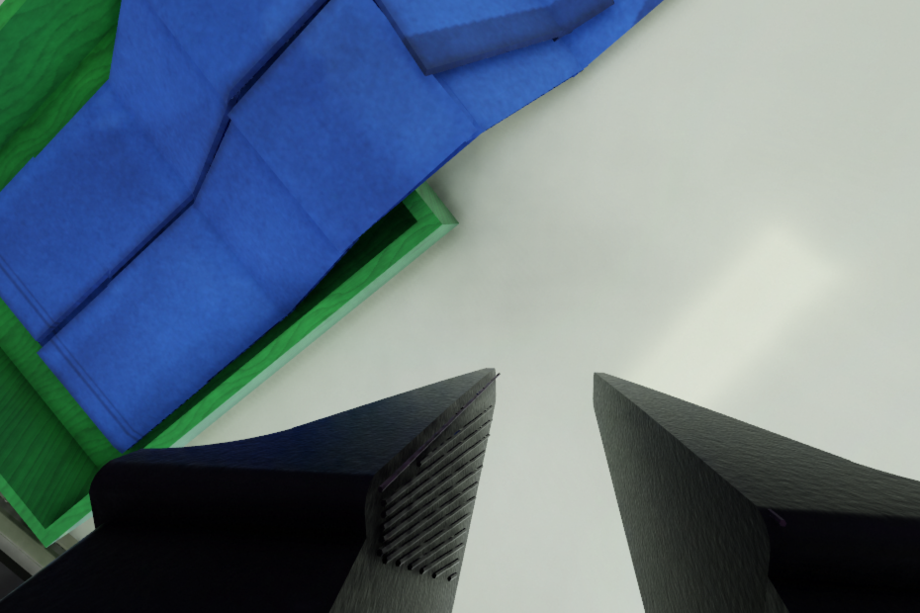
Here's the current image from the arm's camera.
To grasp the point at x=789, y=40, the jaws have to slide right.
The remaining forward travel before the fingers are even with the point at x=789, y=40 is 10.9 centimetres.
